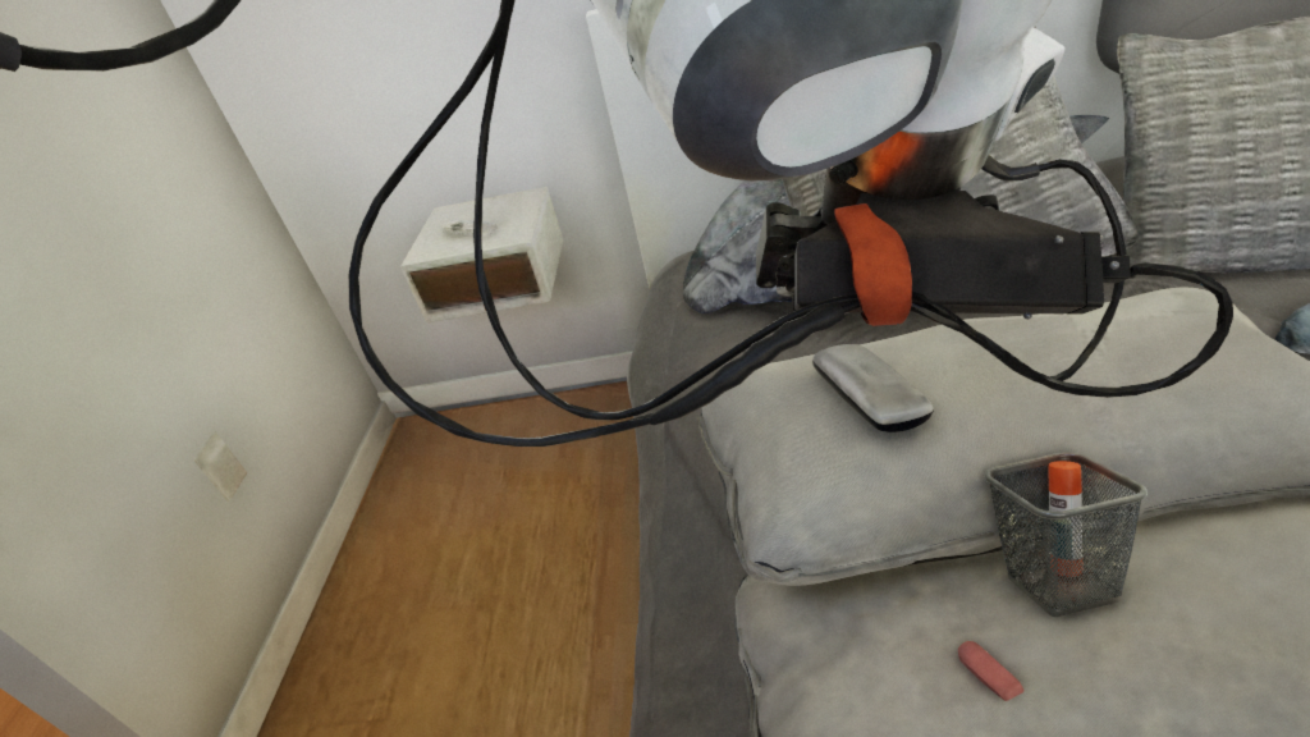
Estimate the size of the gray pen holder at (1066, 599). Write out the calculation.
Actual span ≈ 13.9 cm
Edges: (1058, 452), (1094, 607)
Span in the image = sqrt((1094 - 1058)^2 + (607 - 452)^2) = 159 px
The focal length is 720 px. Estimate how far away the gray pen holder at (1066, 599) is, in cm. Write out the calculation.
Distance = focal length * actual span / span in the image = 720 * 13.9 / 159 = 62.9 cm
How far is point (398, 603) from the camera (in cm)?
167.9
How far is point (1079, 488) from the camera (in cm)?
65.6
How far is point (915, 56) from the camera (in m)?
0.254
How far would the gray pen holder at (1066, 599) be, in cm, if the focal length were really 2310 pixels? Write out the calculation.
Distance = focal length * actual span / span in the image = 2310 * 13.9 / 159 = 201.9 cm
